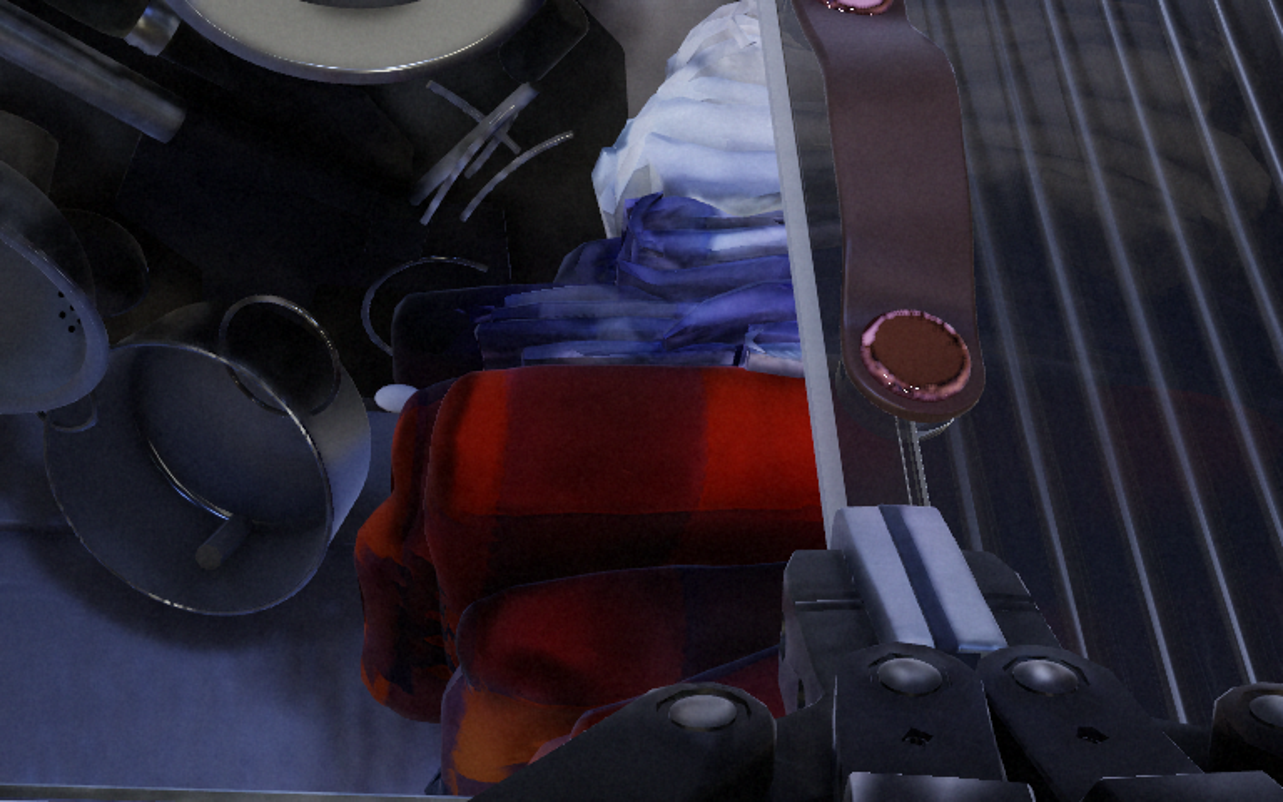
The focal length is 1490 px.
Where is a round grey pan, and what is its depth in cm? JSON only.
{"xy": [249, 458], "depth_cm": 44.5}
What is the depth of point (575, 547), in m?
0.32
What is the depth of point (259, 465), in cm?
44.5
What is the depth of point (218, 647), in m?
0.46
